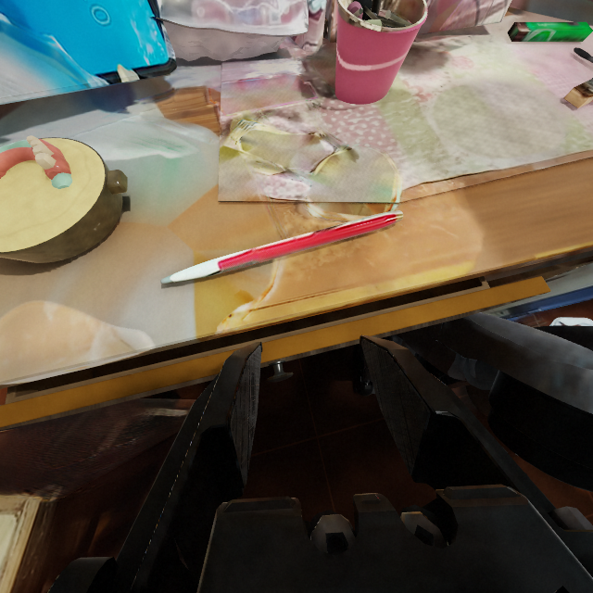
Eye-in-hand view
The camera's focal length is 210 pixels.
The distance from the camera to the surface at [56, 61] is 5.6 inches.
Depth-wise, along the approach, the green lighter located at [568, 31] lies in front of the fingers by 7.8 inches.
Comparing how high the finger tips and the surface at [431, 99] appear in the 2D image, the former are lower.
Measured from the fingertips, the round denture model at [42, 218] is 6.6 inches away.
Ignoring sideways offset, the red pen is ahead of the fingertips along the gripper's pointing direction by 1.9 inches.
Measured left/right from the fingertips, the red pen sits 0.7 inches left.
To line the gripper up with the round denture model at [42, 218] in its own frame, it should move 6.0 inches left and 2.0 inches up.
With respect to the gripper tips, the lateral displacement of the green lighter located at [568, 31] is 10.6 inches right.
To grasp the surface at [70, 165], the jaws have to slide left.
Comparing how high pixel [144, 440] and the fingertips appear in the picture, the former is lower.
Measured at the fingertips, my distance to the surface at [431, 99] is 9.6 inches.
